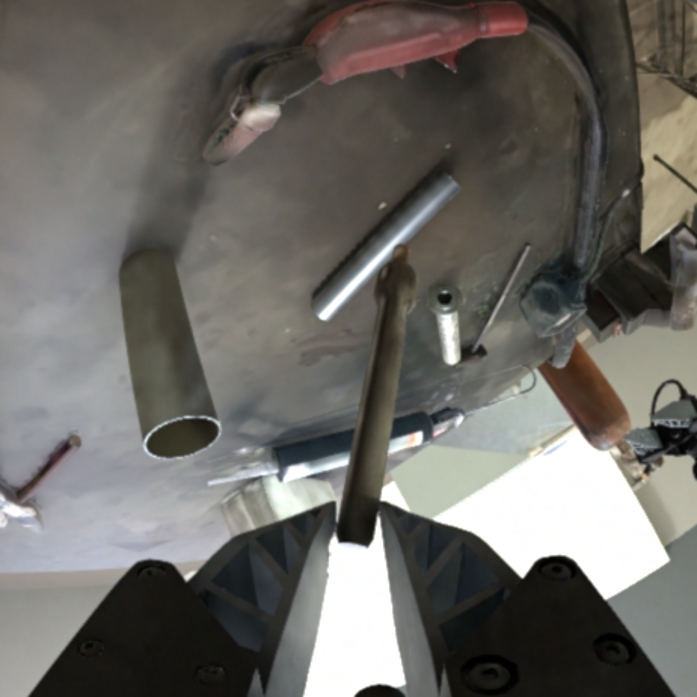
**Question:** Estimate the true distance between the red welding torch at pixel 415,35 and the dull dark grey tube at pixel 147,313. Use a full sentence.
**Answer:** The distance separating the red welding torch at pixel 415,35 and the dull dark grey tube at pixel 147,313 is roughly 0.208 metres.

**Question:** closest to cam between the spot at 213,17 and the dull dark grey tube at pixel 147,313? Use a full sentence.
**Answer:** Between the spot at 213,17 and the dull dark grey tube at pixel 147,313, the lens is nearest to the spot at 213,17.

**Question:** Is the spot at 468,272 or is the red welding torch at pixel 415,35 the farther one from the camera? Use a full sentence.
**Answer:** Depth comparison of the spot at 468,272 and the red welding torch at pixel 415,35: the farther is the spot at 468,272.

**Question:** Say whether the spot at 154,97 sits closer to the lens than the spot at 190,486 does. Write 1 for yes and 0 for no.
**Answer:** 1

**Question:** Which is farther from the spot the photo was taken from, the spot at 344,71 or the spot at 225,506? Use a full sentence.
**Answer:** As for the spot at 344,71 and the spot at 225,506, the farther away is the spot at 225,506.

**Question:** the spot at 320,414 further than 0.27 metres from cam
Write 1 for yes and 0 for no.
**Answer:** 1

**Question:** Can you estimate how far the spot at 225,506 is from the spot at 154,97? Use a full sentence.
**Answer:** The distance of the spot at 154,97 from the spot at 225,506 is about 0.616 metres.

